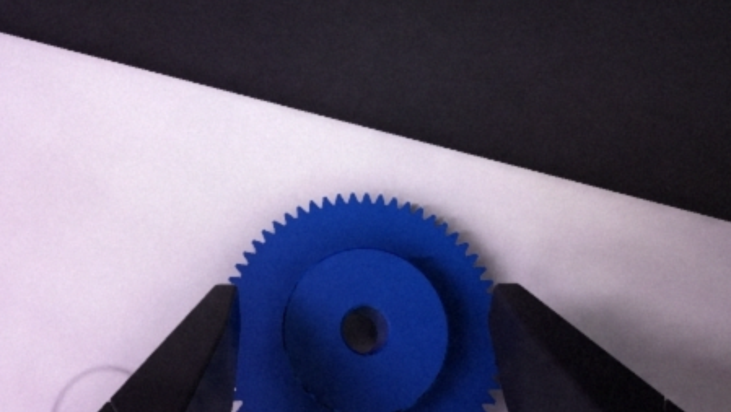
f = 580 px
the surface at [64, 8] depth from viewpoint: 6.2 inches.
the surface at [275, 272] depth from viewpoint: 5.0 inches.
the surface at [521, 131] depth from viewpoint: 6.3 inches.
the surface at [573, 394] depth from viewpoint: 3.3 inches.
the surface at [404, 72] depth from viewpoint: 6.3 inches.
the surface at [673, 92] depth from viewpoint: 6.6 inches.
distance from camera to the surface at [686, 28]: 6.8 inches.
